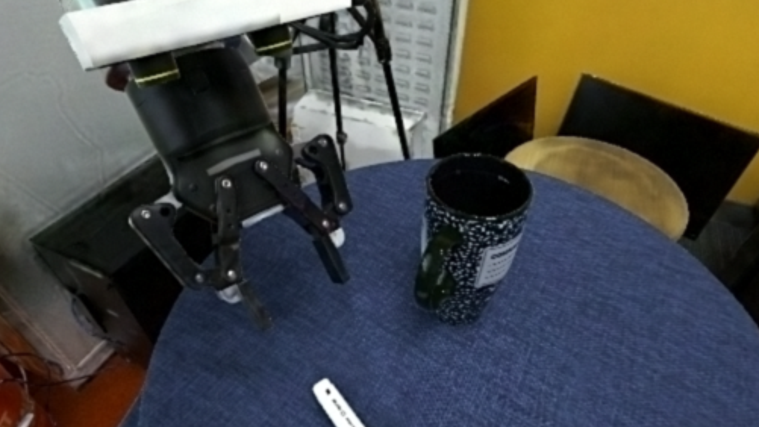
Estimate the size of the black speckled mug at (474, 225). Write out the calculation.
Actual span: about 16.5 cm
Opposite edges: (462, 325), (483, 154)
Span in pixels = sqrt((483 - 462)^2 + (325 - 154)^2) = 172 px
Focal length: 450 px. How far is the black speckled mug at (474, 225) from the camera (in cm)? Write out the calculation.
Distance = focal length * actual span / span in pixels = 450 * 16.5 / 172 = 43.2 cm
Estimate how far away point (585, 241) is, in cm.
55.1
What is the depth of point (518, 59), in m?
1.59
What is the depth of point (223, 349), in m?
0.43
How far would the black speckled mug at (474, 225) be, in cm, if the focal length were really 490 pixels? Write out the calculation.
Distance = focal length * actual span / span in pixels = 490 * 16.5 / 172 = 47.0 cm
